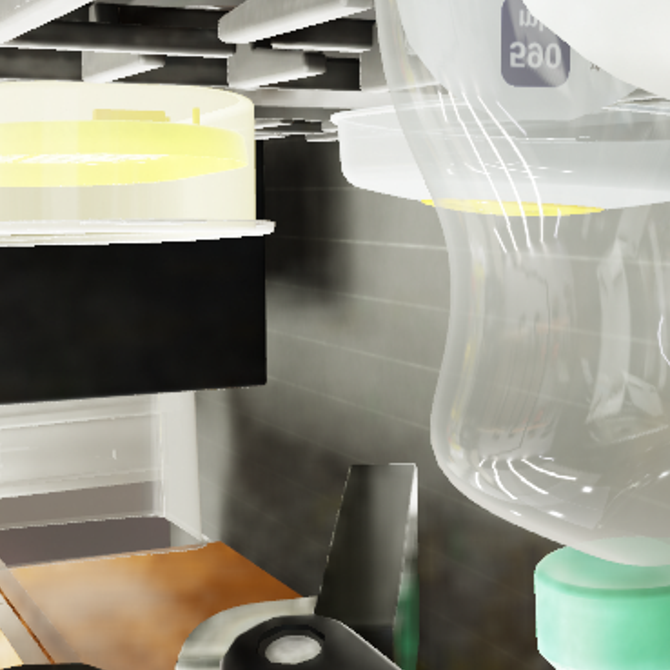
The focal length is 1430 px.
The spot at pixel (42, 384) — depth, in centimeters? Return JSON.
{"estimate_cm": 115.7}
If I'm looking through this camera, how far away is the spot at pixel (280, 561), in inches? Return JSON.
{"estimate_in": 58.0}
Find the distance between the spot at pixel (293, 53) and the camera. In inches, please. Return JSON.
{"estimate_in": 19.3}
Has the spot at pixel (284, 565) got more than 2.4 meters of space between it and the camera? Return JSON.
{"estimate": false}
